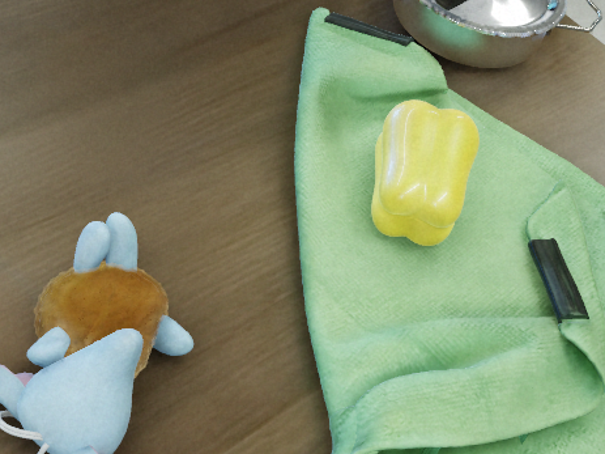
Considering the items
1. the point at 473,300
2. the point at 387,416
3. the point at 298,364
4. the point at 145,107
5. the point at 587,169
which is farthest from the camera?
the point at 587,169

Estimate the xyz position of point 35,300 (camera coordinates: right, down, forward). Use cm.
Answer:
(-10.5, 2.9, 42.8)

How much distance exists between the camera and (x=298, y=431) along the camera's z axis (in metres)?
0.412

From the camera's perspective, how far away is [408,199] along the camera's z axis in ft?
1.483

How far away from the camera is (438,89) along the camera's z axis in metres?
0.542

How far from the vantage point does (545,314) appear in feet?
1.521

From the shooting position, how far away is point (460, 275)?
1.550ft

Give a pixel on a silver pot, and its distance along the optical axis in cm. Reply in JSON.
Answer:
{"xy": [484, 45], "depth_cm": 56.5}

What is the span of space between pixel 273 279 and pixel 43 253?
0.095 metres

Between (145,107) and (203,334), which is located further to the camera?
(145,107)

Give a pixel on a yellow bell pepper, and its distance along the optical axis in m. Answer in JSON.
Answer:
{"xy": [414, 207], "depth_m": 0.455}

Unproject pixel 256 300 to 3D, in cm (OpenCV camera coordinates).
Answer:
(-1.9, 3.1, 44.9)

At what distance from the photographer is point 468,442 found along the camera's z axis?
393 mm

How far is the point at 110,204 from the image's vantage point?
46.7 centimetres

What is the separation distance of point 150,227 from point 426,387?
0.142 m

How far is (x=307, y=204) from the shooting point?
0.473 meters

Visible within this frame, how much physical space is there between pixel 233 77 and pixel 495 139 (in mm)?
136

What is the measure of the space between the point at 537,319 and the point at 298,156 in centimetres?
13.0
